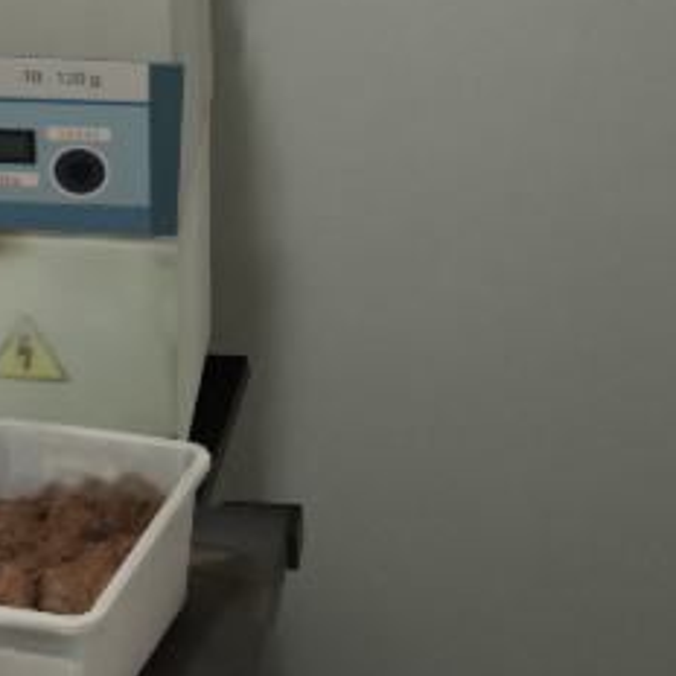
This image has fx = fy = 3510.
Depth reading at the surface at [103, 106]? The surface at [103, 106] sits about 12 feet away.
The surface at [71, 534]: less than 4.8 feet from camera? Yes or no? no
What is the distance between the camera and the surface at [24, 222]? Approximately 12 feet.
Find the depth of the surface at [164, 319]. Estimated at 12 feet.
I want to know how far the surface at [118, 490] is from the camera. It's roughly 11 feet from the lens.
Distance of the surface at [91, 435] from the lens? That's 11 feet.
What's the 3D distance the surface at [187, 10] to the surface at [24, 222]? Somewhere around 1 foot.
